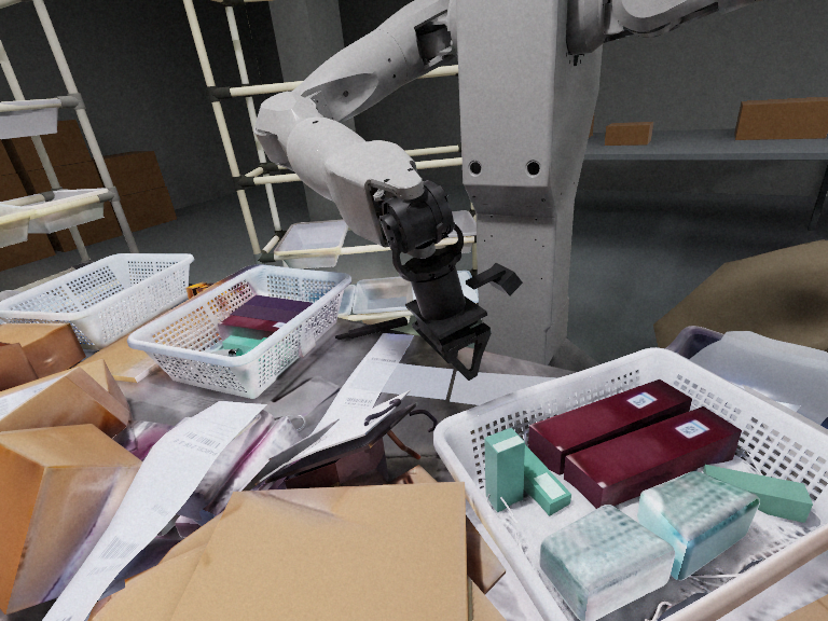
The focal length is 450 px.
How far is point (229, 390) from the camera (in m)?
0.872
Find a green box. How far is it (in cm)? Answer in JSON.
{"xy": [547, 490], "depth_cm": 52.7}
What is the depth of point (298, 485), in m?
0.529
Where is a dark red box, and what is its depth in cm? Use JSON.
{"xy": [701, 444], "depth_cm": 54.0}
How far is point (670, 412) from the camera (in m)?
0.606
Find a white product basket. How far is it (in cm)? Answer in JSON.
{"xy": [216, 381], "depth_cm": 86.4}
